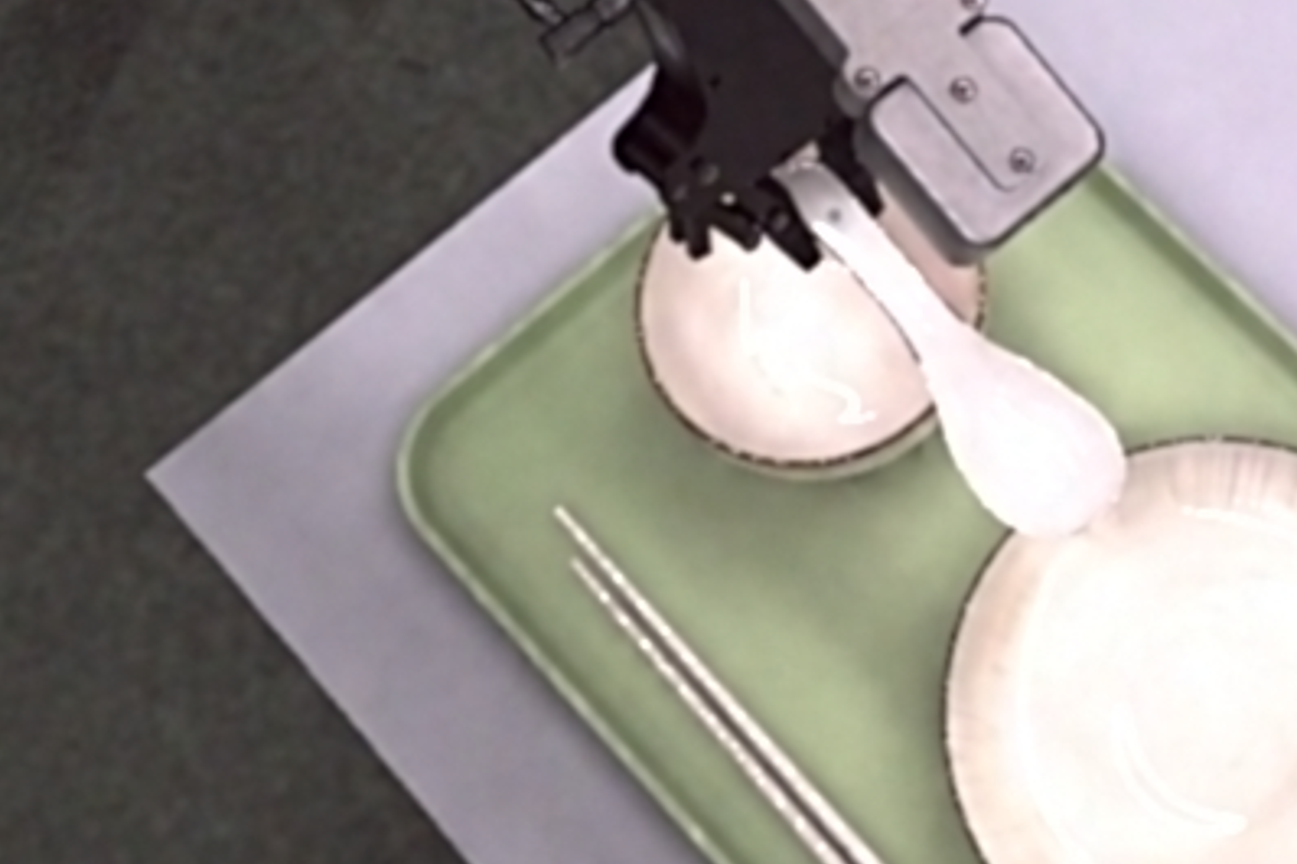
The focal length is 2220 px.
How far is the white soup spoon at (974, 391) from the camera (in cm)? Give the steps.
Physical span ≈ 12.0 cm
Edge pixels: (808, 225), (1100, 517)
Span in pixels = √((1100 − 808)² + (517 − 225)²) = 413 px
Distance = focal length × physical span ÷ span in pixels = 2220 × 12.0 ÷ 413 = 64.5 cm
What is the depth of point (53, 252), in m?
1.468
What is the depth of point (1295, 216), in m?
0.805
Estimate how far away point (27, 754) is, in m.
1.341
